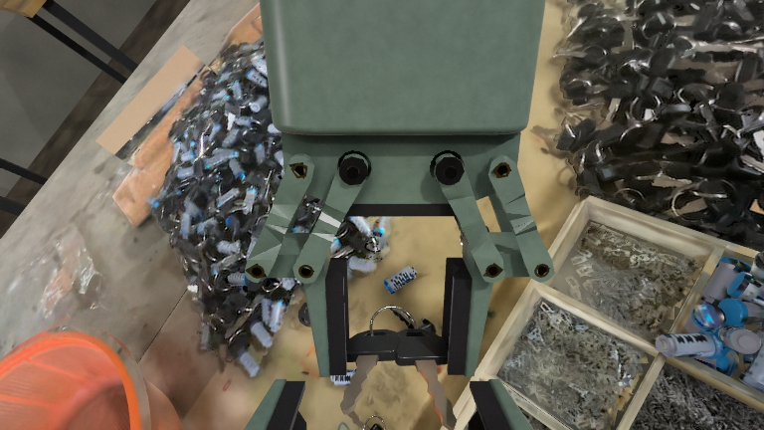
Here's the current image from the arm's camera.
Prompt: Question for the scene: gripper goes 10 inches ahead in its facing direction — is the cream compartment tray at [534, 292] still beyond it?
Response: Nope

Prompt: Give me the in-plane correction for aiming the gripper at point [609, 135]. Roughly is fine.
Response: Slide 8 inches to the right and 4 inches up.

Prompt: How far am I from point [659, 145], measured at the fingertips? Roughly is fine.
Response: About 12 inches from point [659, 145].

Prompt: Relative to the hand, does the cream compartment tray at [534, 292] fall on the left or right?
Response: Looks like right.

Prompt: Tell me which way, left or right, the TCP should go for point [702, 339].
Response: Right, I think.

